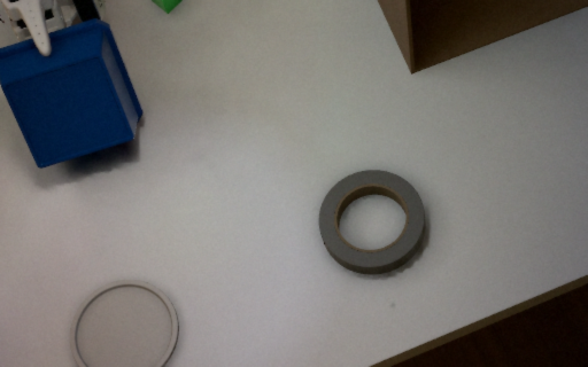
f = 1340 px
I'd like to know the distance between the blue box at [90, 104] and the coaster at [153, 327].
About 21 cm
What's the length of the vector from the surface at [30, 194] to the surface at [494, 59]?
About 46 cm
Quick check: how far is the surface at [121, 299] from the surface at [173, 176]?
About 13 cm
